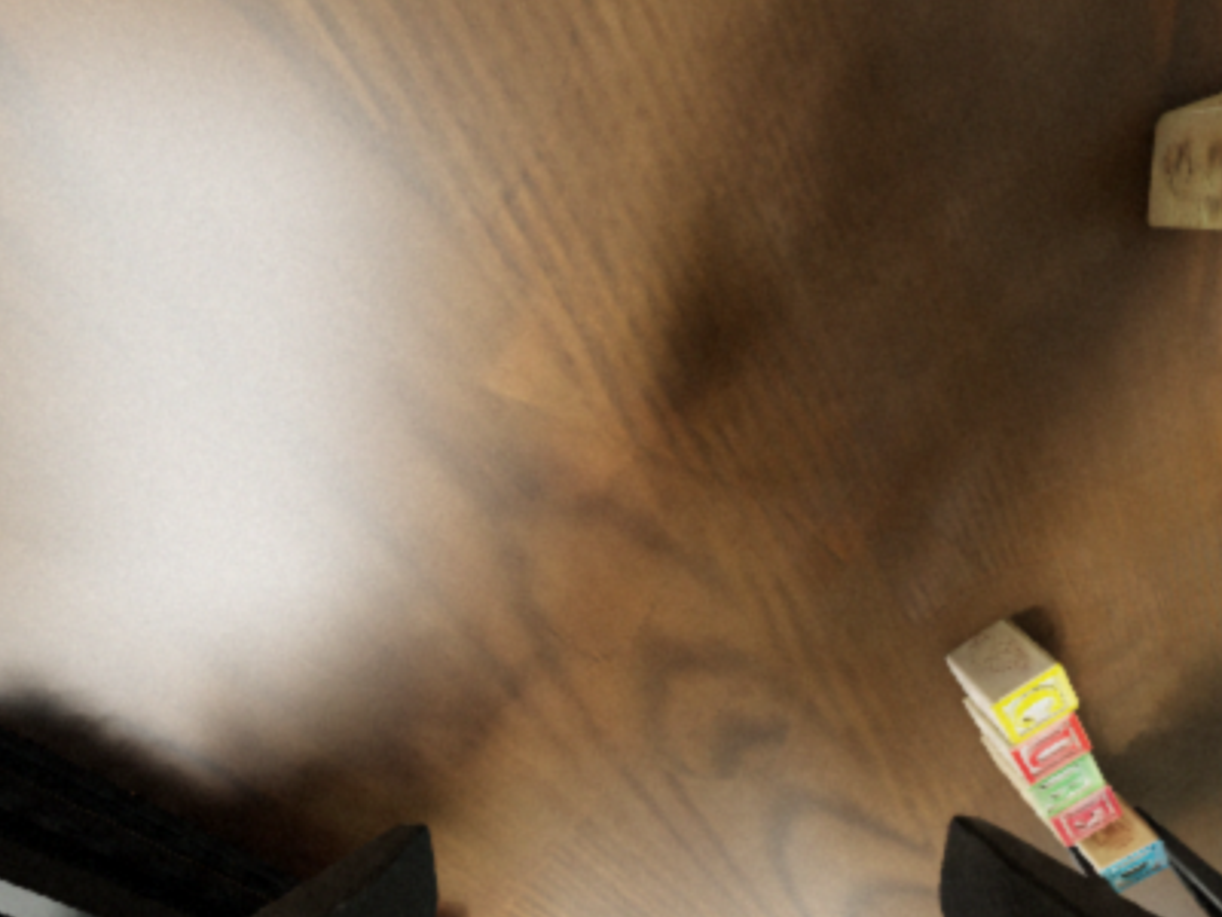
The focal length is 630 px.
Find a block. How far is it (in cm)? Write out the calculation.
Location: (997, 661)
Opposite edges: (978, 703), (1050, 655)
Size in the image = √((1050 - 978)² + (703 - 655)²) = 87 px
True size ≈ 3.2 cm
Distance = focal length × true size / size in the image = 630 × 3.2 / 87 = 23.2 cm
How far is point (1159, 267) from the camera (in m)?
0.200
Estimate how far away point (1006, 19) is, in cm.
16.0
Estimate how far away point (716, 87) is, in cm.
15.5
